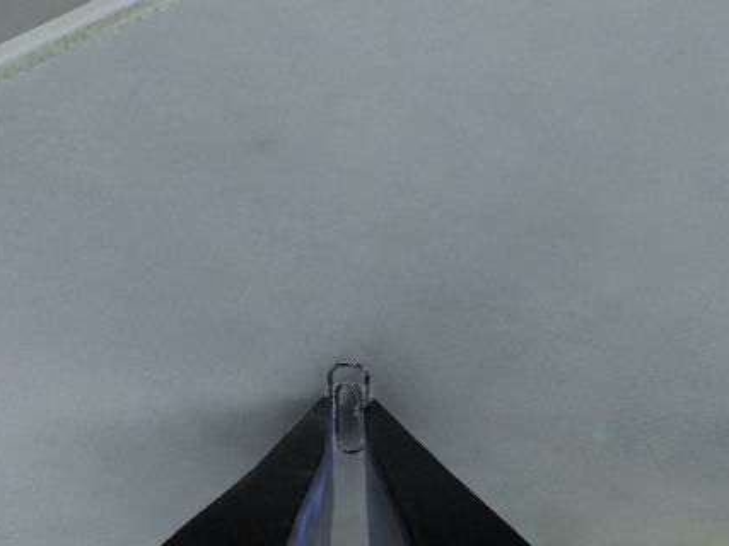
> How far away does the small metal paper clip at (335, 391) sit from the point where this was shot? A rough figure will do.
Roughly 13 cm.
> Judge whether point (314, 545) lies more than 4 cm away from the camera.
Yep.
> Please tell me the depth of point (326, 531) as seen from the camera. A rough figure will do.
Roughly 11 cm.
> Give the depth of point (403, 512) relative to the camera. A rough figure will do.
Roughly 9 cm.
